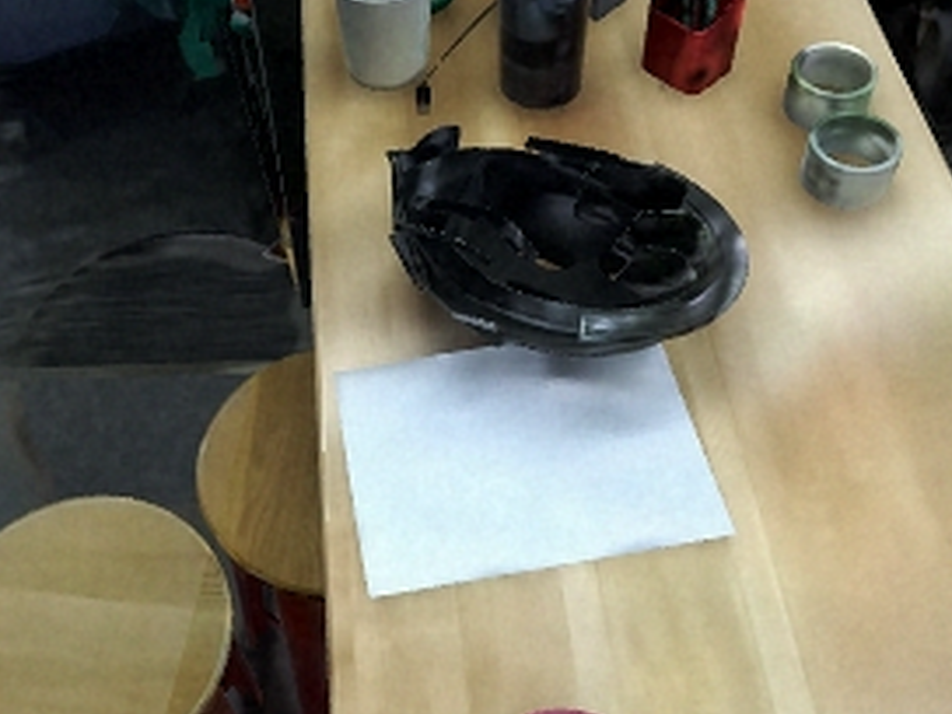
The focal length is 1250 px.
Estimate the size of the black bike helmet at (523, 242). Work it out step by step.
Physical size ≈ 27.7 cm
Edge pixels: (392, 222), (745, 277)
Size in pixels = sqrt((745 - 392)^2 + (277 - 222)^2) = 357 px
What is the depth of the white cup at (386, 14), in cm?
125.0
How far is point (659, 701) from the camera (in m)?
0.882
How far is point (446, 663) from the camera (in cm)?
91.3
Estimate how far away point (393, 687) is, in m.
0.905
